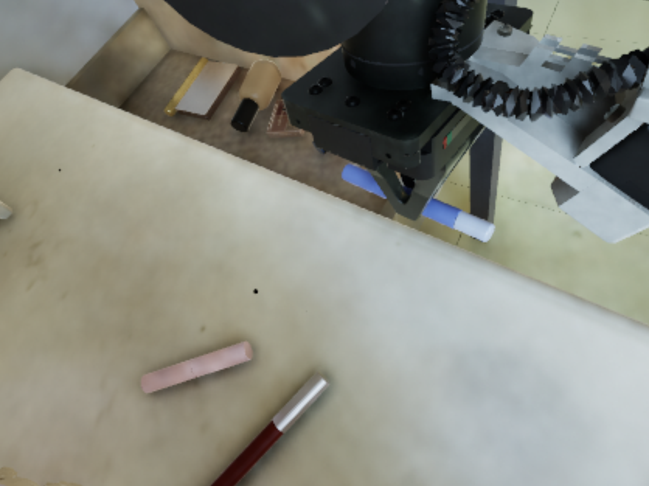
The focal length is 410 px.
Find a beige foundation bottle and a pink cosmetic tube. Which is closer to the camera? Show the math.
Beige foundation bottle: at (256, 79), depth ≈ 57.3 cm
Pink cosmetic tube: at (190, 368), depth ≈ 28.8 cm
Compare the depths: 28.8 < 57.3
Closer to the camera: pink cosmetic tube
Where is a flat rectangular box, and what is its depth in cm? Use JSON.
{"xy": [208, 89], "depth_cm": 63.8}
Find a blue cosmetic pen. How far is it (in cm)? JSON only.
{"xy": [444, 215], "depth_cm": 22.6}
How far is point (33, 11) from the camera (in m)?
0.639
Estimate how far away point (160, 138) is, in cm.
43.4
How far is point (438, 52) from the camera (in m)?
0.128
